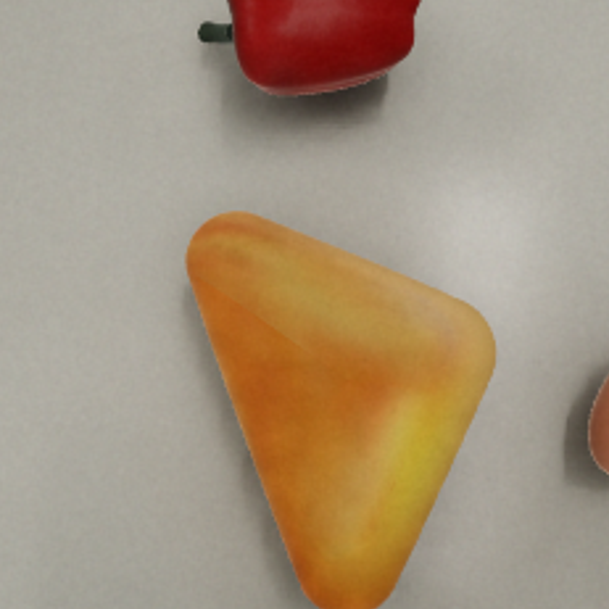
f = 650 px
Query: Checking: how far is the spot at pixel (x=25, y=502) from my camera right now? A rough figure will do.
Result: The spot at pixel (x=25, y=502) appears at a camera distance of 9 inches.
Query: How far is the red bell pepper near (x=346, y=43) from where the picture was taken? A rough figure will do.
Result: The red bell pepper near (x=346, y=43) lies at roughly 8 inches from the camera.
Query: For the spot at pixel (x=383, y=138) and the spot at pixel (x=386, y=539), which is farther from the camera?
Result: Comparing the spot at pixel (x=386, y=539) and the spot at pixel (x=383, y=138), the more distant object is the spot at pixel (x=383, y=138).
